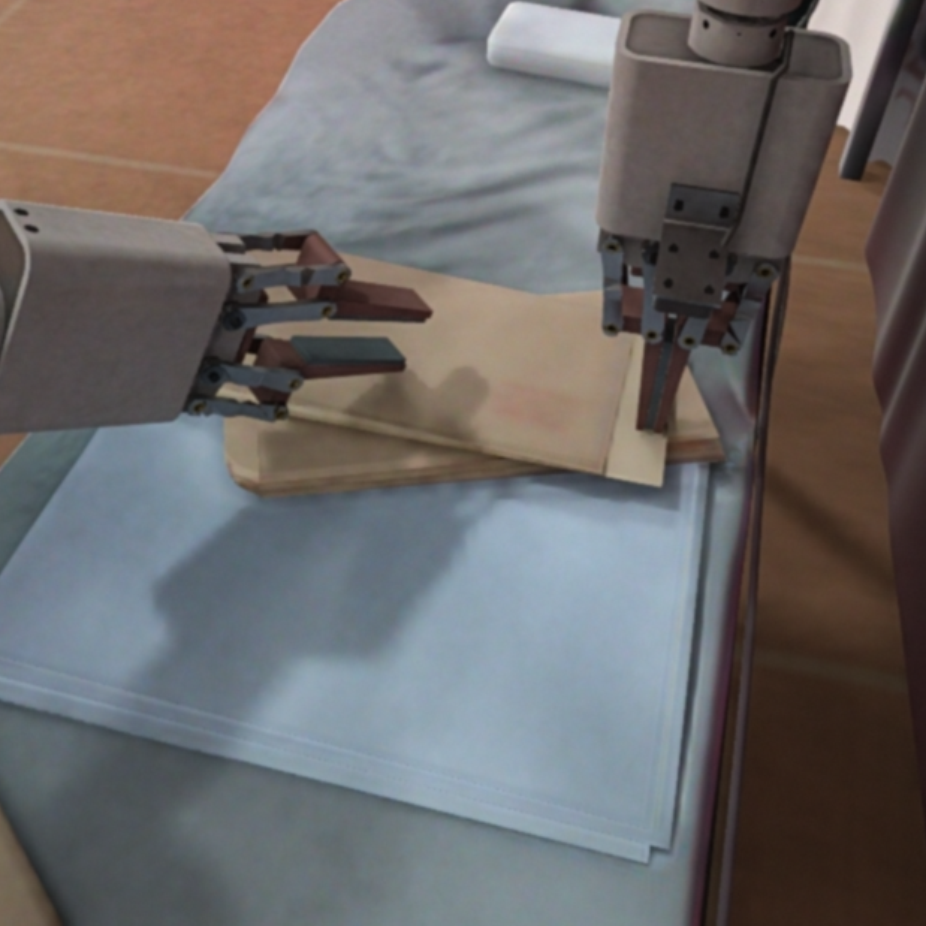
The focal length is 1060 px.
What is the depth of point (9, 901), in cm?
37.5
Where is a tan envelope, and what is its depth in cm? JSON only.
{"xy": [635, 460], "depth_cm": 51.5}
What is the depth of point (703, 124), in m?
0.399
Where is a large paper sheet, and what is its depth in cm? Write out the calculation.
Pixel: (474, 582)
Edge pixels: (9, 561), (674, 647)
Span in pixels = √((674 − 9)² + (647 − 561)²) = 671 px
True span ≈ 29.9 cm
Depth = focal length × true span / span in pixels = 1060 × 29.9 / 671 = 47.2 cm
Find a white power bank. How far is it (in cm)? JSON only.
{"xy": [590, 50], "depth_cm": 78.9}
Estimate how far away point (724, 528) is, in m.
0.515
